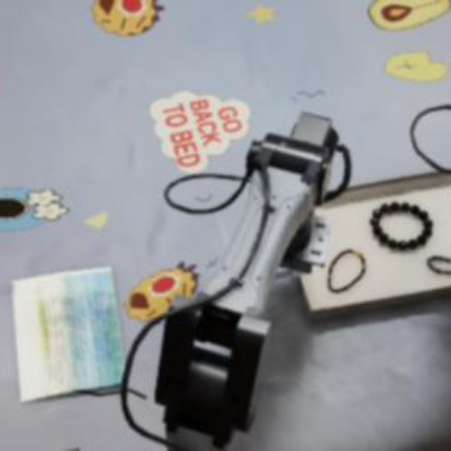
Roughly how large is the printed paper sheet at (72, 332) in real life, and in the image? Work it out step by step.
Physical size: about 13.8 cm
Edge pixels: (16, 340), (118, 326)
Apparent size = sqrt((118 - 16)^2 + (340 - 326)^2) = 103 px
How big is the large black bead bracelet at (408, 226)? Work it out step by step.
Physical size: about 9.1 cm
Edge pixels: (371, 226), (433, 226)
Apparent size = 433 - 371 = 62 px
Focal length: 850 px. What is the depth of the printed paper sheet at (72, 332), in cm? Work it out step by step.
Distance from the camera = focal length * physical size / apparent size = 850 * 13.8 / 103 = 113.9 cm
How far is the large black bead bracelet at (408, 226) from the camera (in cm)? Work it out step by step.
Distance from the camera = focal length * physical size / apparent size = 850 * 9.1 / 62 = 124.8 cm
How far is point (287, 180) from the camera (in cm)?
85.9
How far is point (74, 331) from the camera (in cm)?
115.7
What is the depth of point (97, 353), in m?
1.144
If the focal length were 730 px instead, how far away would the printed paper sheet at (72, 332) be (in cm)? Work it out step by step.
Distance from the camera = focal length * physical size / apparent size = 730 * 13.8 / 103 = 97.8 cm
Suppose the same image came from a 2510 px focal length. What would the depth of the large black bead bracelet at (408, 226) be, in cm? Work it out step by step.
Distance from the camera = focal length * physical size / apparent size = 2510 * 9.1 / 62 = 368.4 cm
